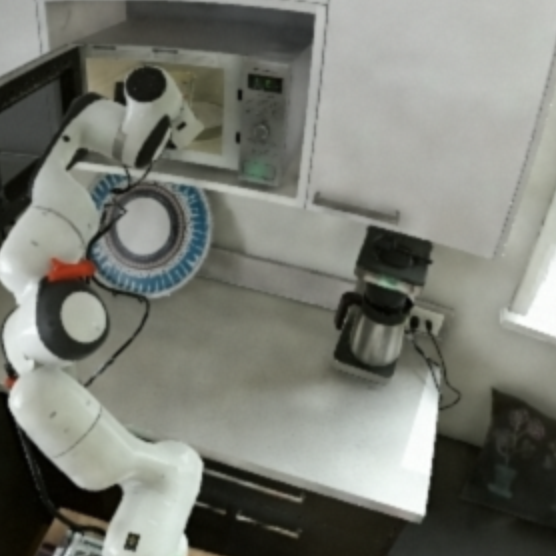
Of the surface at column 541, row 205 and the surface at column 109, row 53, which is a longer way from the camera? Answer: Probably the surface at column 541, row 205.
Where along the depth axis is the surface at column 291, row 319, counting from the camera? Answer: 170 centimetres.
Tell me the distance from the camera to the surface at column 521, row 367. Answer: 170 centimetres.
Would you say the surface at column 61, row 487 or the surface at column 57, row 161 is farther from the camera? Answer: The surface at column 61, row 487 is deeper.
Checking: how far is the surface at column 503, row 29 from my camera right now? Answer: Estimated at 90 centimetres.
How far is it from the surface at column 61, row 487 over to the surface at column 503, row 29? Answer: I get 167 centimetres.
